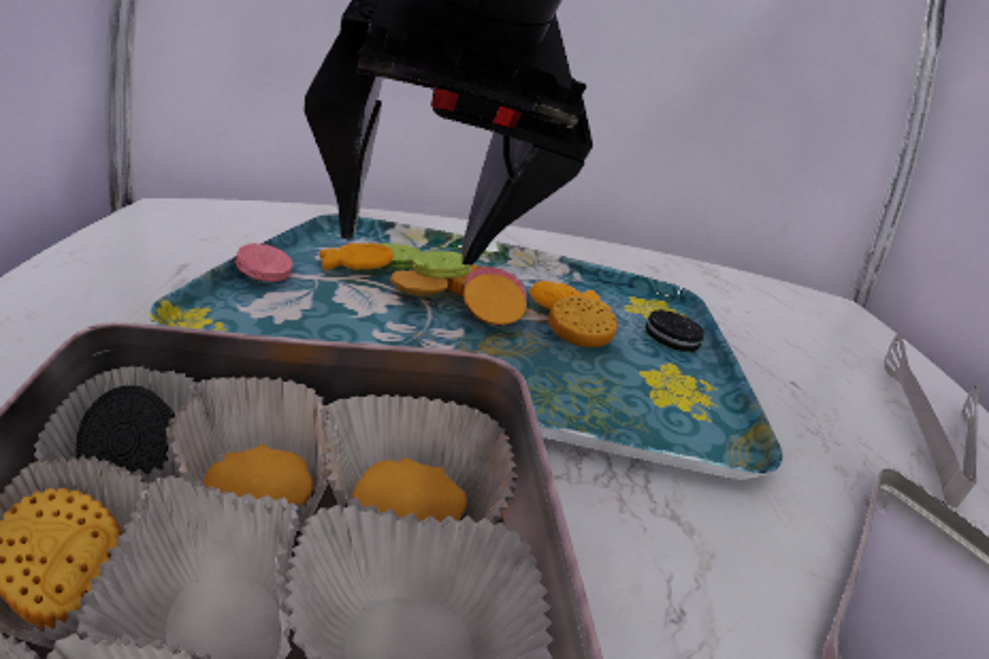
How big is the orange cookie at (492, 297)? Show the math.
Physical span ~ 4.3 cm
Endpoints: (473, 278), (516, 321)
Apparent span = sqrt((516 - 473)**2 + (321 - 278)**2) = 61 px
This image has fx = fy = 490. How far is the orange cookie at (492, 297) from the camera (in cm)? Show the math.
Distance from the camera = focal length * physical span / apparent span = 490 * 4.3 / 61 = 34.5 cm
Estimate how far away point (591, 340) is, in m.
0.315
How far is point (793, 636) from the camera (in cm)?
14.6
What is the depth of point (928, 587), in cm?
16.1
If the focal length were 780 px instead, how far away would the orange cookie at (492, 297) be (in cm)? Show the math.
Distance from the camera = focal length * physical span / apparent span = 780 * 4.3 / 61 = 55.0 cm
